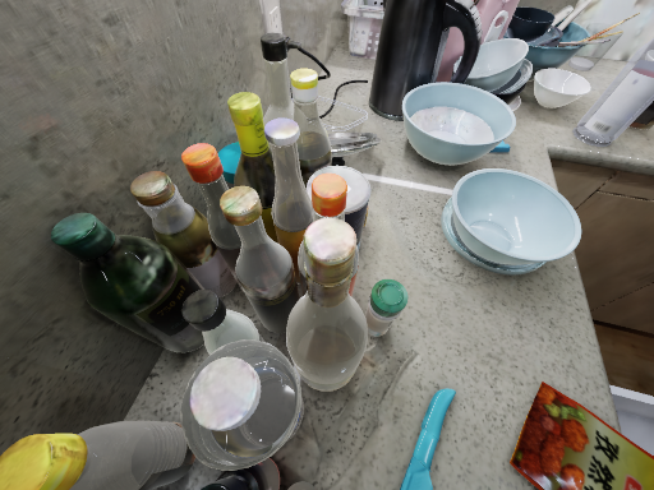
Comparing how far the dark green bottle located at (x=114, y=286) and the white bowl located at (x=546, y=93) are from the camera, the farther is the white bowl.
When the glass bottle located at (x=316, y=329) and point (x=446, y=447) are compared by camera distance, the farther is point (x=446, y=447).
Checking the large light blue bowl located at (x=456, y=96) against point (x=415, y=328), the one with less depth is point (x=415, y=328).
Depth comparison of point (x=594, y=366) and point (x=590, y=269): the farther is point (x=590, y=269).
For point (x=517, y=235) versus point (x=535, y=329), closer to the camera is point (x=535, y=329).
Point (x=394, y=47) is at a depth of 59 centimetres.
